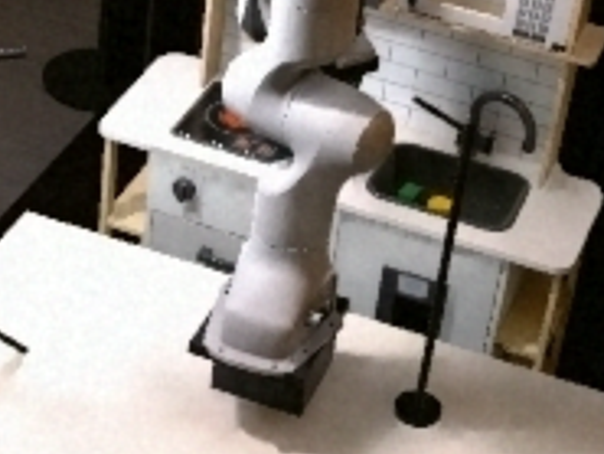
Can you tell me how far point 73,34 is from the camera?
451.3cm

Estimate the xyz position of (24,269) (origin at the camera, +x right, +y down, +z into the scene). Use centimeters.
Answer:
(-42.8, 6.5, 304.6)

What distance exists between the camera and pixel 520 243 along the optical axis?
3048 millimetres

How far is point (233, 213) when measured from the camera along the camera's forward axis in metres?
3.182

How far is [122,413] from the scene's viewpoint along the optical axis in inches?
110.17

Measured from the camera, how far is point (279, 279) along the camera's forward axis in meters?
2.713

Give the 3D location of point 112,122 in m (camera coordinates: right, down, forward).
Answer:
(-0.307, -0.169, 3.200)

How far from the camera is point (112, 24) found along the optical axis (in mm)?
4228

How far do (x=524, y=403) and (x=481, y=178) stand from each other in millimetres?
456

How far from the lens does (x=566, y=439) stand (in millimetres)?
2859

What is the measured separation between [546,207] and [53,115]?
143.7cm

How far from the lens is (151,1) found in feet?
13.797

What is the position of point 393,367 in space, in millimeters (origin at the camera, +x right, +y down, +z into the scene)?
(136, 210, 2950)

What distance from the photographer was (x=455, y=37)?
10.416 ft
